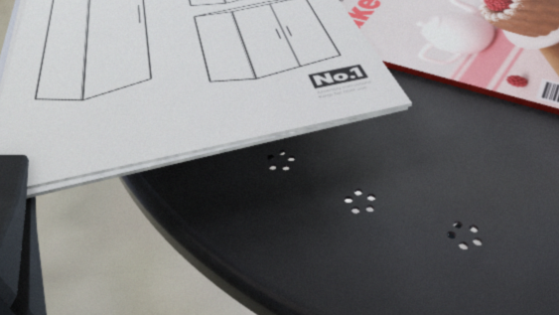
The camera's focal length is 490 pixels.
**Depth check: is the surface at x=393, y=255 in front of the surface at x=463, y=88 from the camera's point of view?**
yes

**Depth check: is the surface at x=142, y=166 in front of the surface at x=410, y=149 from the camera's point of view?**
yes

**Camera distance of the white booklet at x=142, y=167?**
Depth: 218 mm.

**Compute the depth of the surface at x=324, y=123 in camera coordinates.**
About 230 mm.

**Now find how far the white booklet at x=142, y=167 is from the surface at x=393, y=255.**
127 mm

**How far from the camera would you say the surface at x=336, y=302 is?**
I'd say 225 mm.

**How far does the surface at x=165, y=96 lie from the point of view of this shot?**
I'd estimate 249 mm.

